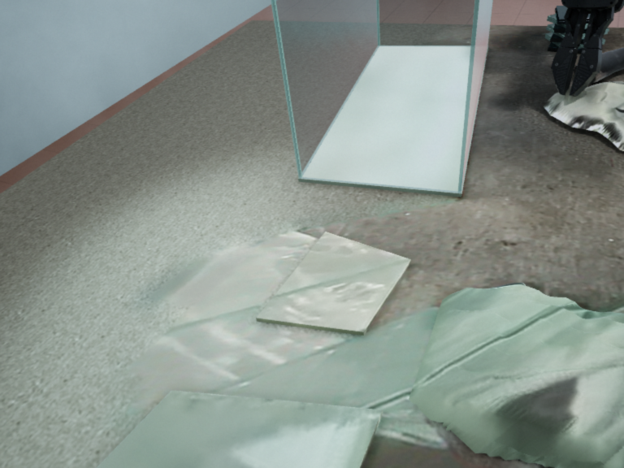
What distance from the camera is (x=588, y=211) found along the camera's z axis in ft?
2.191

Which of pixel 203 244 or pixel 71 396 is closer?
pixel 71 396

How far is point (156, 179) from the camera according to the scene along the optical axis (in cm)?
85.8

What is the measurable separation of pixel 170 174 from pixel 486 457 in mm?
657

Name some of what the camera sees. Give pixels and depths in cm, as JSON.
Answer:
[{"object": "tile", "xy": [342, 283], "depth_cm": 60.8}]

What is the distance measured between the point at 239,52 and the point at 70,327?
902 mm

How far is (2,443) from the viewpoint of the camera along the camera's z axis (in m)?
0.503

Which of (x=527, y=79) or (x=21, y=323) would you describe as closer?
(x=21, y=323)

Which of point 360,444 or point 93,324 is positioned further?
point 93,324

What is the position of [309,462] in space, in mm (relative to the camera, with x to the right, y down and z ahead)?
(-2, 203, 442)

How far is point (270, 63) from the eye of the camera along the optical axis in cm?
120.6

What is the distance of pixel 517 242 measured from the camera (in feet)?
2.094

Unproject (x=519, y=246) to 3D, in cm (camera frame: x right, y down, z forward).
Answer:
(26.3, 1.6, 63.2)

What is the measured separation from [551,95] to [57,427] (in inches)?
36.83

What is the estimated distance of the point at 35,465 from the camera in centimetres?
48.1

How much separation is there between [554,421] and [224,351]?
33.4cm

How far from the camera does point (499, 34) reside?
3.877ft

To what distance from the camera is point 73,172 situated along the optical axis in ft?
2.982
